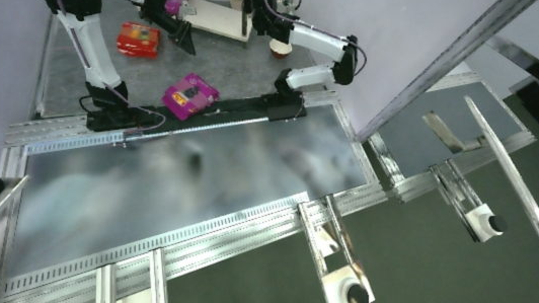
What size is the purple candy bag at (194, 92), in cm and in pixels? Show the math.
True size ≈ 17.7 cm
Opposite edges: (170, 109), (208, 84)
Size in pixels = √((208 - 170)² + (109 - 84)²) = 45 px
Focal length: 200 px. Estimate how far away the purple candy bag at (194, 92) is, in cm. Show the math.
Depth = focal length × true size / size in pixels = 200 × 17.7 / 45 = 78.7 cm
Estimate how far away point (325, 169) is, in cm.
84.4
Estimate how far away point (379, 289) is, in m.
1.406
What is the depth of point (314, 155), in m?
0.861
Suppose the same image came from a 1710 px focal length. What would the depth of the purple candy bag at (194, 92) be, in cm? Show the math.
Depth = focal length × true size / size in pixels = 1710 × 17.7 / 45 = 672.6 cm
